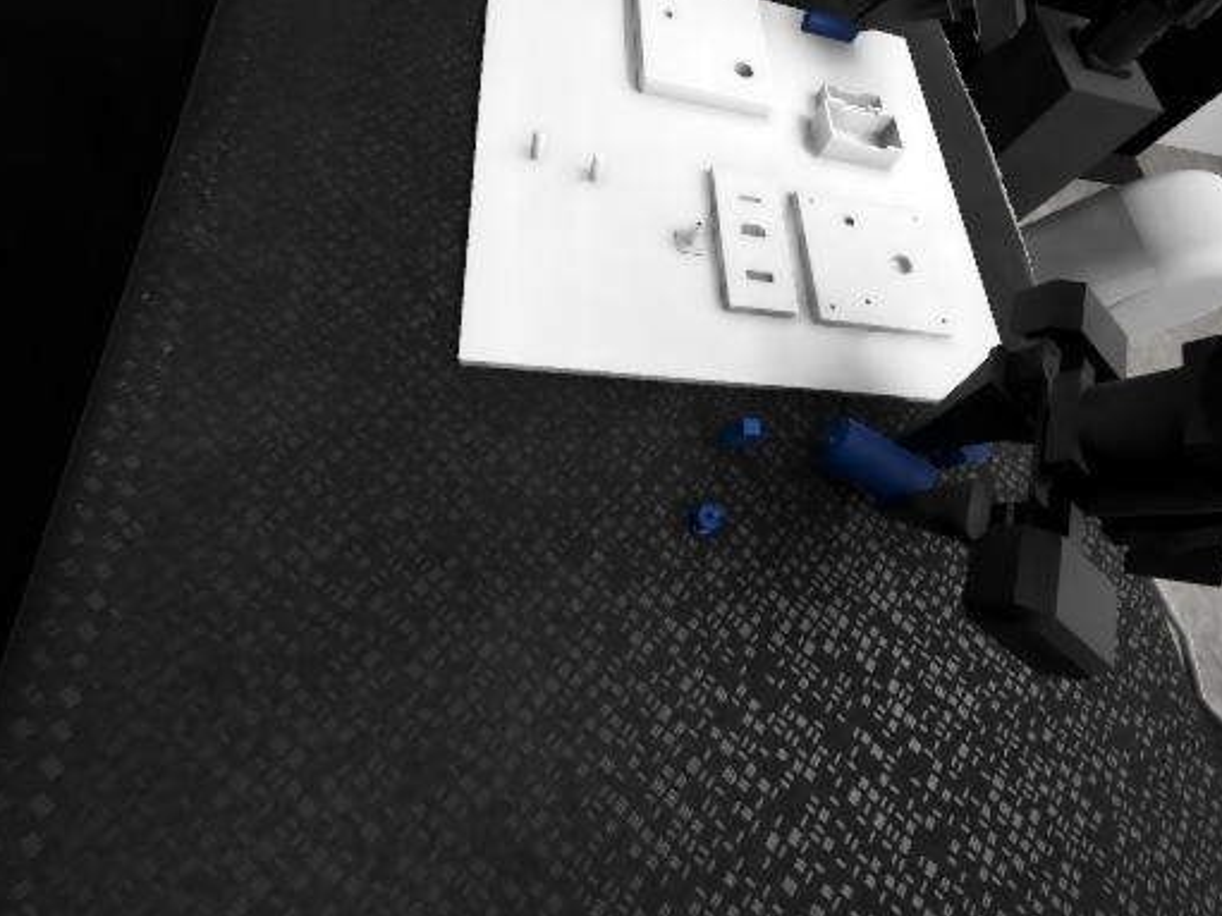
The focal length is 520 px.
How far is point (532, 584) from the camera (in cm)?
25.4
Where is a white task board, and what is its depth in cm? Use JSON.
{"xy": [735, 211], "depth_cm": 35.3}
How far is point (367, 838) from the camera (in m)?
0.206
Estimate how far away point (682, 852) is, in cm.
23.0
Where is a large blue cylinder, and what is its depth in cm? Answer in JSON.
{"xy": [850, 453], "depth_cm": 29.0}
